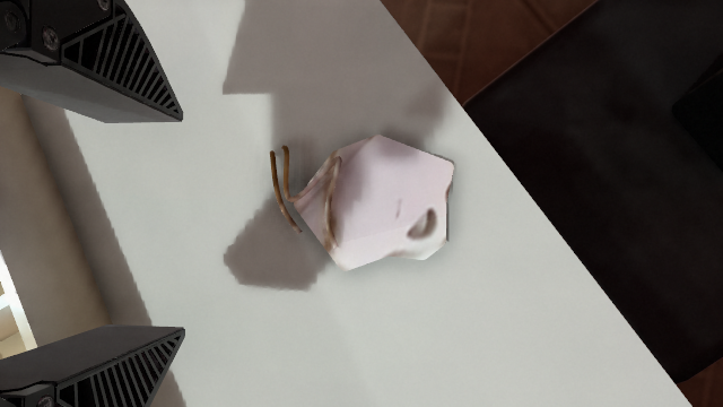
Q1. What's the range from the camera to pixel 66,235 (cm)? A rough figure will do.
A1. 25 centimeters

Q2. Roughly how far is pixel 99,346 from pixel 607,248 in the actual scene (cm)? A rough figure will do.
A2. 90 centimeters

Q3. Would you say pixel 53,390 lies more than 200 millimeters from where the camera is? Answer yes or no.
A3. No

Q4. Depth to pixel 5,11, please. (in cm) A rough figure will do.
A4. 11 centimeters

